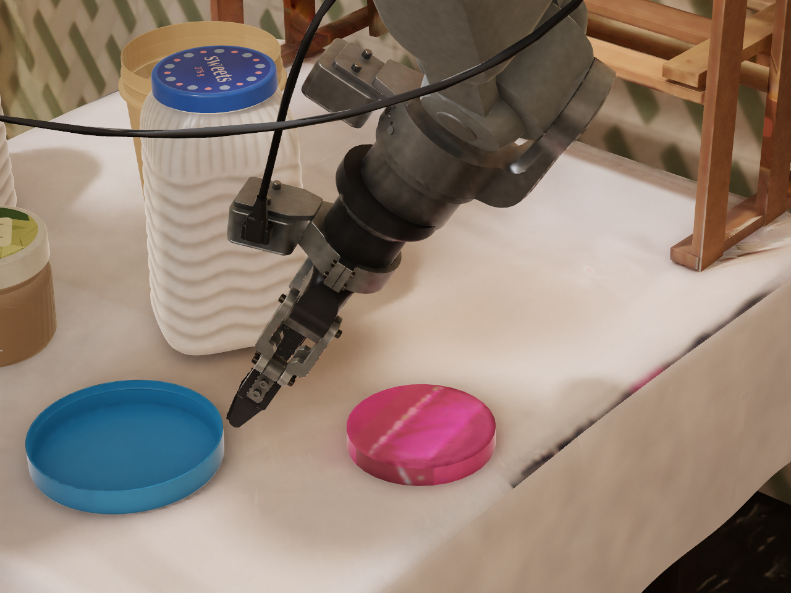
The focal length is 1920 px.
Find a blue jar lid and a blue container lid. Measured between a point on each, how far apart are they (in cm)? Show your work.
Blue jar lid: pixel (199, 80), depth ~ 131.5 cm
Blue container lid: pixel (179, 442), depth ~ 129.4 cm
Gap in the image plane ~ 24.7 cm
Depth gap = 131.5 - 129.4 = 2.1 cm
Straight-line distance = sqrt(gap in the image plane**2 + depth gap**2) = sqrt(24.7**2 + 2.1**2) = 24.8 cm
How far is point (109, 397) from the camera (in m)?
1.334
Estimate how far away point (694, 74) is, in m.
1.412
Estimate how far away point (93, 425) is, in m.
1.314
